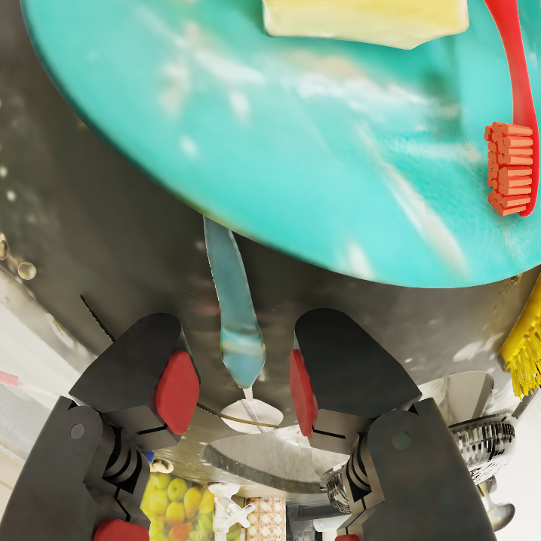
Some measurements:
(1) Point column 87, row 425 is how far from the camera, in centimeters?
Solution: 6.4 cm.
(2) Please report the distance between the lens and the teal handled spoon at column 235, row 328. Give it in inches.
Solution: 4.4 in.
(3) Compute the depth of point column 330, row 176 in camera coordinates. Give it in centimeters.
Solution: 6.1 cm.
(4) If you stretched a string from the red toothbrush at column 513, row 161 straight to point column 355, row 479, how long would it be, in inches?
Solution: 4.3 in.
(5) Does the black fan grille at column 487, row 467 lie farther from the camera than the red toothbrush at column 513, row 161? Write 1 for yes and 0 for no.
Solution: 1
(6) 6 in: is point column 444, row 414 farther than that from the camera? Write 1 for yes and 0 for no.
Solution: 1
